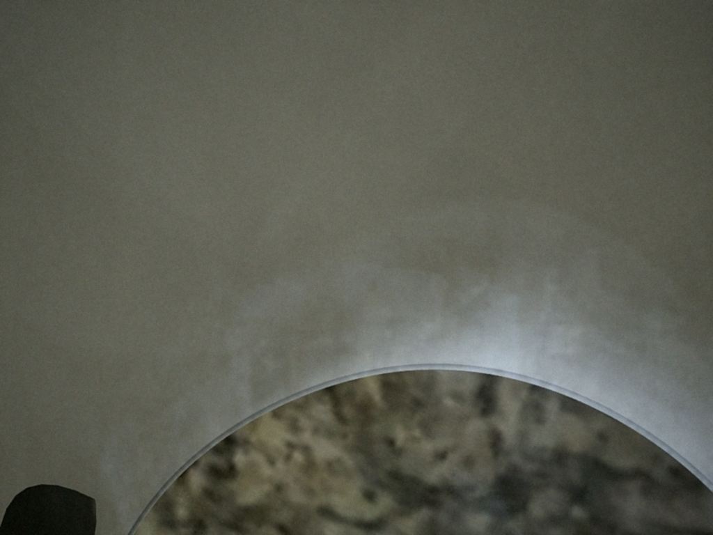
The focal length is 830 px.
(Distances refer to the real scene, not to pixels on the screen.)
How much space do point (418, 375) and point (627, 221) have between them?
0.11 meters

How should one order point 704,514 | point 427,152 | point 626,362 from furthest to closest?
1. point 704,514
2. point 626,362
3. point 427,152

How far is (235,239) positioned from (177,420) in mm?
29

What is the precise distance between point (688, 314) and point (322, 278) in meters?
0.04

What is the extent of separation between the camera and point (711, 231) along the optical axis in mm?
83

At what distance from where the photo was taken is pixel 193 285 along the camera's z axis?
88mm

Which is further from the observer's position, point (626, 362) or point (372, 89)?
point (626, 362)

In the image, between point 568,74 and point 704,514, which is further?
point 704,514

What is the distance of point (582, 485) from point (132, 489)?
12.0cm

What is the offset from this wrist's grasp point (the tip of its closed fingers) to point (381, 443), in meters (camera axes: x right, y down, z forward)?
(-0.004, 0.027, 0.095)

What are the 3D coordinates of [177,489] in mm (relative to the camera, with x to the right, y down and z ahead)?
(-41, 51, 191)

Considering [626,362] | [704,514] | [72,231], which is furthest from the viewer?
[704,514]

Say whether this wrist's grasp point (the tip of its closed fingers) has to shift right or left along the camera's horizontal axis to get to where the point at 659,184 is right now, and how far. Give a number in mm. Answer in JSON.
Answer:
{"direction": "right", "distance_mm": 20}

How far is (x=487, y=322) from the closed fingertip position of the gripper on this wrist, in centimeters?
1.8

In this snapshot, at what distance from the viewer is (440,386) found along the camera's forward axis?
19.8cm

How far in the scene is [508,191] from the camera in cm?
9.3

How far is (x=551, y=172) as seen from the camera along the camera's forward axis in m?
0.09

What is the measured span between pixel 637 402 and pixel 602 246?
0.096 ft

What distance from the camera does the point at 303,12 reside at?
7.0 centimetres

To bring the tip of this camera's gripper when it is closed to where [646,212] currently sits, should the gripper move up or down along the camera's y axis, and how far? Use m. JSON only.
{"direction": "up", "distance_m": 0.020}

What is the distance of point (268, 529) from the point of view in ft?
0.62

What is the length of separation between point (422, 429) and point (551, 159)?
11.9cm

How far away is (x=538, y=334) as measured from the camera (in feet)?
0.37

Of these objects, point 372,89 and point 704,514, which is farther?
point 704,514

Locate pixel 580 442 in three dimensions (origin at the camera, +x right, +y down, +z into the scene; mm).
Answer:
(52, 41, 194)

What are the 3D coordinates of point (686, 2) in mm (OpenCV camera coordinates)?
(26, -21, 67)

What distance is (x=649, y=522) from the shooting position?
0.617ft
